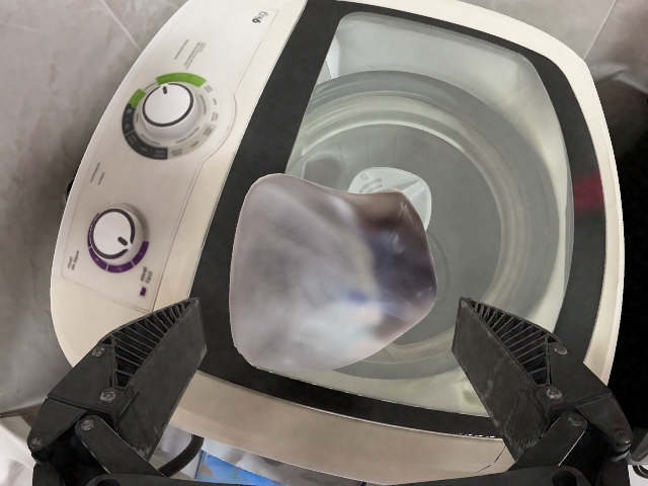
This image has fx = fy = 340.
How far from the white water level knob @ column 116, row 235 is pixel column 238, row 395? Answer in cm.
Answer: It comes to 18 centimetres.
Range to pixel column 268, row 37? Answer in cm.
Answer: I'd estimate 35 centimetres.
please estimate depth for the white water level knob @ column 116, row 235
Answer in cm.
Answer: I'd estimate 26 centimetres.
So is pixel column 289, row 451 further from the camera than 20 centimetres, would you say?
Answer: Yes
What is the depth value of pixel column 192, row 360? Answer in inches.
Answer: About 5 inches from the camera.
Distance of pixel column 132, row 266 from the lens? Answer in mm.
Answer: I'd say 278 millimetres.
